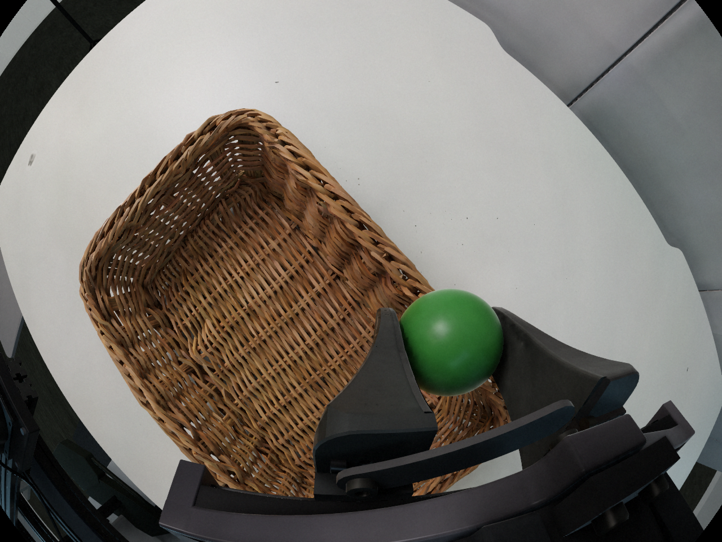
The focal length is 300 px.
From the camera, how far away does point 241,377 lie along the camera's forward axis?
208mm

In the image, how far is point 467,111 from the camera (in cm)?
24.8

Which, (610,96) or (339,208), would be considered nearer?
(339,208)

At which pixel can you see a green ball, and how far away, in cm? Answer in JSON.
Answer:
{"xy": [453, 358], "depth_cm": 9.4}

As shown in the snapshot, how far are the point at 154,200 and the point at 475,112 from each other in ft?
0.946

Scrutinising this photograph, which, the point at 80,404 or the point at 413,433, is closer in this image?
the point at 413,433

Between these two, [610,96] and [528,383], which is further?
[610,96]

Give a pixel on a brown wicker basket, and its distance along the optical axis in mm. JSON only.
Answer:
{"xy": [300, 192], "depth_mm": 184}

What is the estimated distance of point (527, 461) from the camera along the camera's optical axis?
81mm

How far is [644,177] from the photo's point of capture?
268mm

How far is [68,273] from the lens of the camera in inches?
8.58

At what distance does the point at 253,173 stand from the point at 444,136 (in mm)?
170

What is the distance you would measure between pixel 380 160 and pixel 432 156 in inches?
1.84

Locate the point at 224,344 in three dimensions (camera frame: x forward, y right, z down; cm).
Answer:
(20.6, -10.5, 5.6)

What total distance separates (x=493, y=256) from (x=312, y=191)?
0.162 m

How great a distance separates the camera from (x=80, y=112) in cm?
23.1

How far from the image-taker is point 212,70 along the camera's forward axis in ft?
0.790

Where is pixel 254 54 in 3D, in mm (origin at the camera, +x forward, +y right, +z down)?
(244, -114, -231)

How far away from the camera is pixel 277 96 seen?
9.48 inches
